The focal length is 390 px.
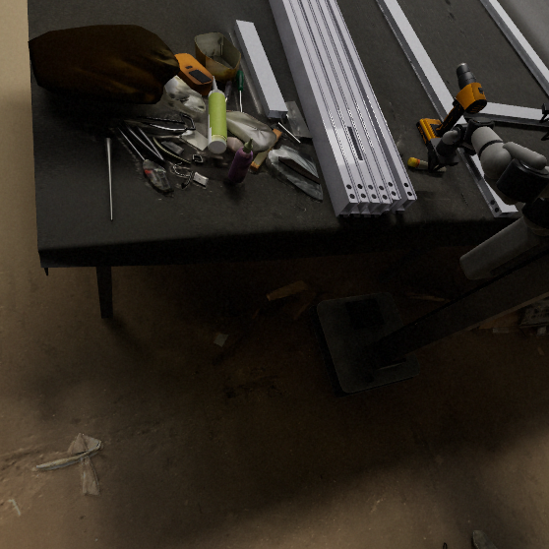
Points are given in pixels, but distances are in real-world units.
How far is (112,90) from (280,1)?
83.2 cm

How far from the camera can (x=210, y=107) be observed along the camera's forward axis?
1118 millimetres

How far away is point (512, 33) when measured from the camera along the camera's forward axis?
2180 mm

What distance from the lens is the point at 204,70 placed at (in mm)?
1173

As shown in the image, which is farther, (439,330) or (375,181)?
(439,330)

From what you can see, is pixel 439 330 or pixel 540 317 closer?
pixel 439 330

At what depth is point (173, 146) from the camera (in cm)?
105.8

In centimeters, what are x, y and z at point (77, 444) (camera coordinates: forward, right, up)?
(154.2, -77.4, -66.7)

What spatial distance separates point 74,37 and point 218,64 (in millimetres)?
389

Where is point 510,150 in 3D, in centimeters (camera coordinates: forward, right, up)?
(86.8, 52.0, 27.5)

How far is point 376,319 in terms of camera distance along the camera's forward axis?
81.12 inches

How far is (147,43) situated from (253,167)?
0.445 metres

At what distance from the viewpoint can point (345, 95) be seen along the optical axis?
1.309m

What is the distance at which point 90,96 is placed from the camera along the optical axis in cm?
96.0

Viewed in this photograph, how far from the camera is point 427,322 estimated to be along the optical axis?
5.255 feet

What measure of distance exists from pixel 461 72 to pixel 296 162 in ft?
2.283

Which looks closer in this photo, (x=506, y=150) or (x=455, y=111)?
(x=506, y=150)

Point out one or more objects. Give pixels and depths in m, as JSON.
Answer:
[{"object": "long white bar", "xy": [506, 21], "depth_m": 2.222}, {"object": "dark brown bag", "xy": [88, 54], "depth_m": 1.003}, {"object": "short white profile", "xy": [271, 101], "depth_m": 1.240}]
